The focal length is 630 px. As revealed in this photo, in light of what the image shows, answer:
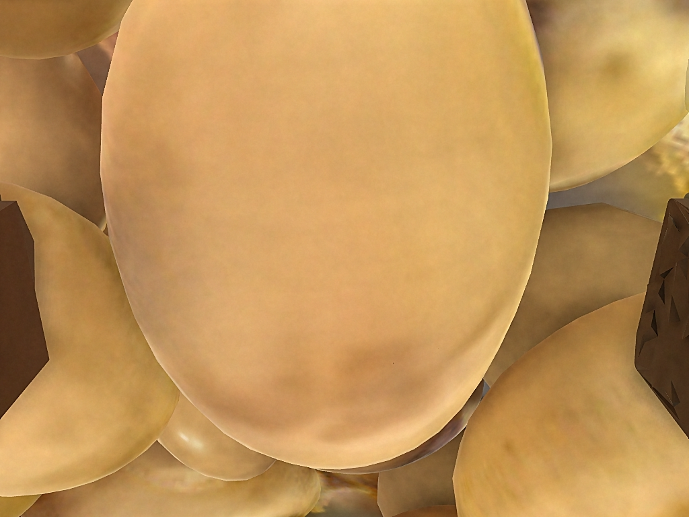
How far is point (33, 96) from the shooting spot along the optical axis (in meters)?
0.140

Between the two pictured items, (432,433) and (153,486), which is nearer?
(432,433)

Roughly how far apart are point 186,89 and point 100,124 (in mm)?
91

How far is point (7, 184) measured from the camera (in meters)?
0.112

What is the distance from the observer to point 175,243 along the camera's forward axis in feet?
0.251

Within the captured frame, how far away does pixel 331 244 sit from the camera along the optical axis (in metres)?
0.074

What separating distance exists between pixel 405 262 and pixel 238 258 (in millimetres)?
20

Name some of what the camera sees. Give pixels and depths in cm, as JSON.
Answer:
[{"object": "potato", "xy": [381, 182], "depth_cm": 7.1}]

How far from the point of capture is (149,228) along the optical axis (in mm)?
78

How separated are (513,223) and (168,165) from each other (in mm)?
46

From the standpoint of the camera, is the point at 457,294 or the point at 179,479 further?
the point at 179,479

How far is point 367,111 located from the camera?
6.8cm

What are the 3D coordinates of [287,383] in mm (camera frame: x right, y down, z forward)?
(-8, 18, 89)

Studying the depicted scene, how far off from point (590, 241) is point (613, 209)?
1.1 centimetres

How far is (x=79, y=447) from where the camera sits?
0.395 ft

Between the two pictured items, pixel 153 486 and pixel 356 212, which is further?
pixel 153 486

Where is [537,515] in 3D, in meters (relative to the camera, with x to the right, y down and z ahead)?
(0.032, 0.043, 0.104)

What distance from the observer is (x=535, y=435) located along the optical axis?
0.107 meters
